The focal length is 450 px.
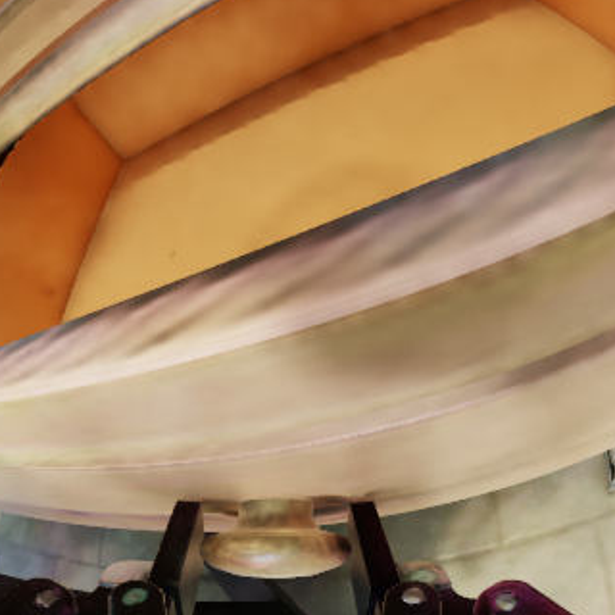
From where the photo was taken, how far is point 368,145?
0.291 metres

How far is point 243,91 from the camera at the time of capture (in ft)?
1.402

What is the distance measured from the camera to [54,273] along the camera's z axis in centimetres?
35.4

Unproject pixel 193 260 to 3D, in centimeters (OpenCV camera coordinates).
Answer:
(-8.1, -3.2, 30.9)

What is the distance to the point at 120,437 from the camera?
0.286 ft

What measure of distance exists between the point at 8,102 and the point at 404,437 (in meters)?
0.288

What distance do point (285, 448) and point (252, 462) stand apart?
0.011 m

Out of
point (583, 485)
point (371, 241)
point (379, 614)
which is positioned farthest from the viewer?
point (583, 485)

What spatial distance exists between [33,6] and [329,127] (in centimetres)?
23.0

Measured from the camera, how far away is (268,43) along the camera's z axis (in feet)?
1.261

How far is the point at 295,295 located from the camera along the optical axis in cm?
6.3

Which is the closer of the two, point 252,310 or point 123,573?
point 252,310

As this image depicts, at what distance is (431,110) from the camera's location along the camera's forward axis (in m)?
0.280

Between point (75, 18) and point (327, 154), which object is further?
point (327, 154)

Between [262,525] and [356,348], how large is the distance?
0.074m

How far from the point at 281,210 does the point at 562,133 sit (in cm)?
25.0

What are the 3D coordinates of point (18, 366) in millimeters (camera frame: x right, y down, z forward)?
(-66, 17, 88)

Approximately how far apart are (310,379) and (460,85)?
0.292 meters

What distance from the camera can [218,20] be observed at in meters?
0.360

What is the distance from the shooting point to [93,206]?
42.1 centimetres

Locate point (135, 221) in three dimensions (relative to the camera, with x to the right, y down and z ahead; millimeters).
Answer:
(-158, -75, 383)

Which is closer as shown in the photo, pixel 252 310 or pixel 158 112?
pixel 252 310

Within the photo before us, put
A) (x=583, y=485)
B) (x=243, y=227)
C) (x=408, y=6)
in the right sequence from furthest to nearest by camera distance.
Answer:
(x=583, y=485) → (x=408, y=6) → (x=243, y=227)
